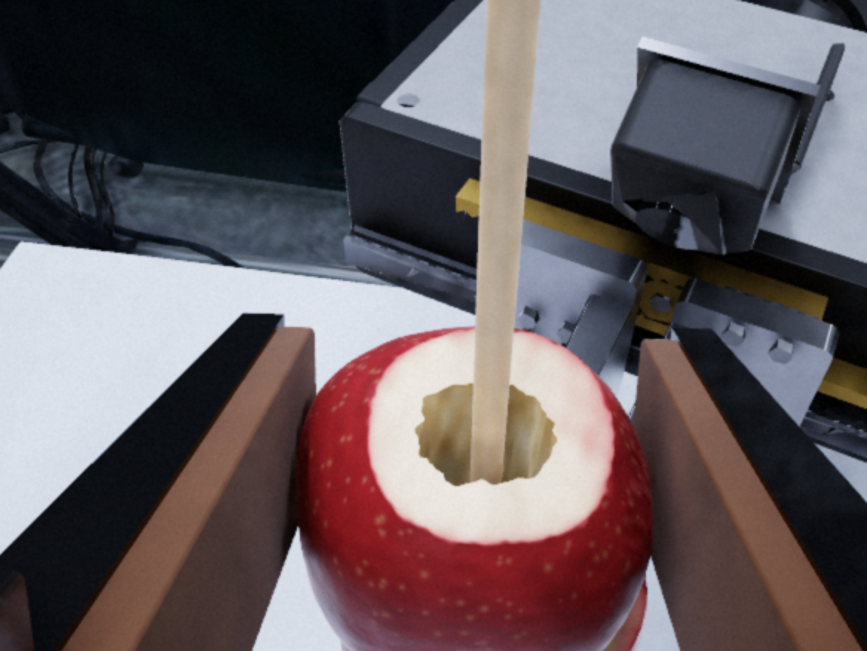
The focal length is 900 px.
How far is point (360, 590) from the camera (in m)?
0.064
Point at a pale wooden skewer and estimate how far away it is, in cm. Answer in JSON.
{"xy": [505, 85], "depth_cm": 4.6}
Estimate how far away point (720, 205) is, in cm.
13.4
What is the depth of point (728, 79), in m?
0.133
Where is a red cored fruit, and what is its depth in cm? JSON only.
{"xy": [533, 572], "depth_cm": 6.3}
